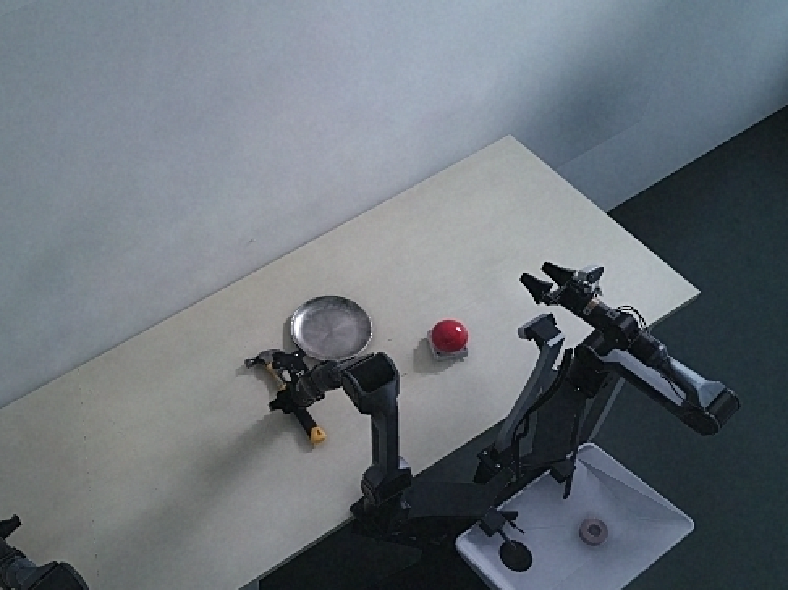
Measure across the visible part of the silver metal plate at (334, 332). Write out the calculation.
True size: about 20.5 cm
Edge pixels: (289, 328), (372, 328)
Size in the image = 372 - 289 = 83 px
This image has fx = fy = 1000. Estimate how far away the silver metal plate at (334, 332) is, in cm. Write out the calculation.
Depth = focal length * true size / size in the image = 1000 * 20.5 / 83 = 247.0 cm
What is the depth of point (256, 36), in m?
2.00
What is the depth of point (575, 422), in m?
2.37
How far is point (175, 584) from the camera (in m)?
2.12
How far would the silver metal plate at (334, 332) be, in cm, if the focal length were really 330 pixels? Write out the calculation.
Depth = focal length * true size / size in the image = 330 * 20.5 / 83 = 81.5 cm
